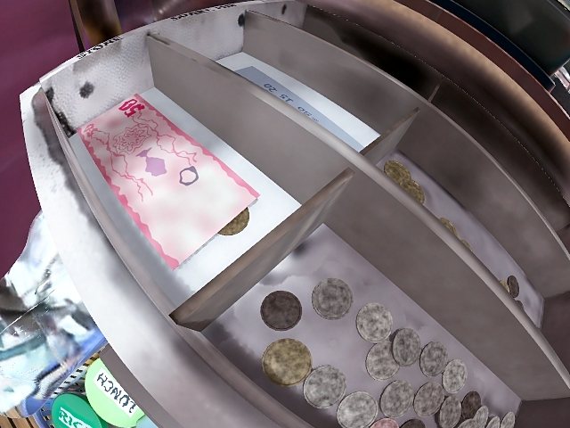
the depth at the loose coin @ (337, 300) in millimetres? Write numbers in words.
one hundred twenty-eight millimetres
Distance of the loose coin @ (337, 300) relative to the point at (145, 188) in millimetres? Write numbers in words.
one hundred twenty-seven millimetres
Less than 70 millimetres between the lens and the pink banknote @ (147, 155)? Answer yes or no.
no
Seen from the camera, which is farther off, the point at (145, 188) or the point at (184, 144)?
the point at (184, 144)
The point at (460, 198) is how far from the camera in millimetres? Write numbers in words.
one hundred eighty-six millimetres
